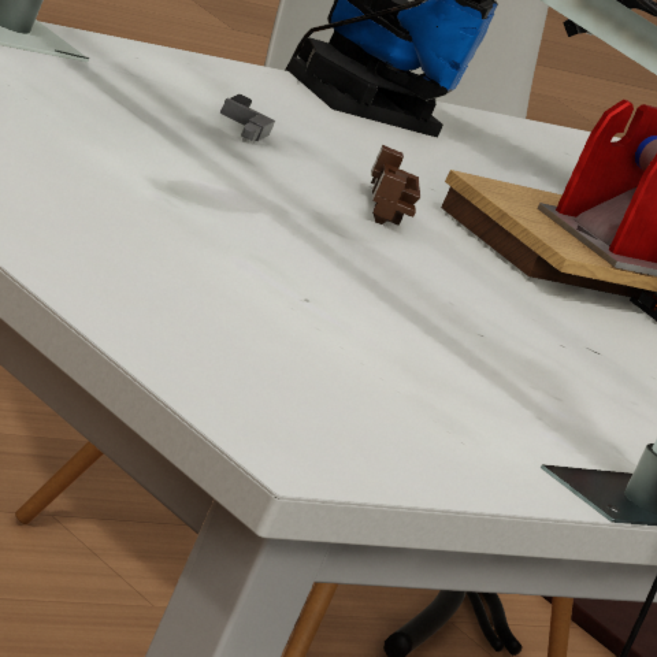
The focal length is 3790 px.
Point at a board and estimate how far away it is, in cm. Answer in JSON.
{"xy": [503, 229], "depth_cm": 262.0}
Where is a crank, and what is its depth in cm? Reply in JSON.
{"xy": [260, 125], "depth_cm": 263.0}
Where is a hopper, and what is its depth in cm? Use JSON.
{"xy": [405, 193], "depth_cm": 256.8}
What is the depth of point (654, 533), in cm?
219.0
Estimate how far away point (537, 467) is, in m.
2.199
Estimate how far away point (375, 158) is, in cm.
273.6
